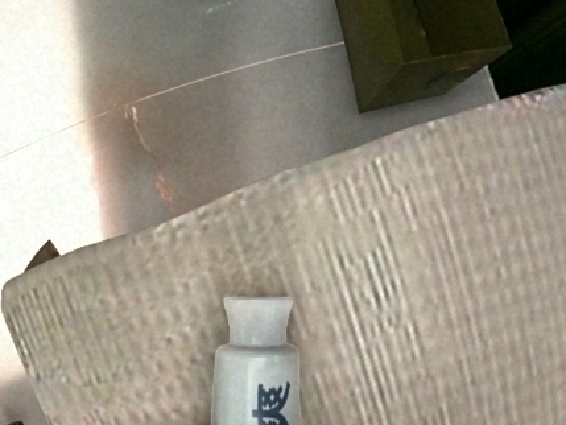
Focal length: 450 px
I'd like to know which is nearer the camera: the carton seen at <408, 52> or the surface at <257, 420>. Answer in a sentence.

The surface at <257, 420> is nearer the lens.

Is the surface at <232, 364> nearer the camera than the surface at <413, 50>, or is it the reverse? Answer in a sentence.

The surface at <232, 364> is nearer.

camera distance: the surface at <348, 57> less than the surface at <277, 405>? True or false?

False

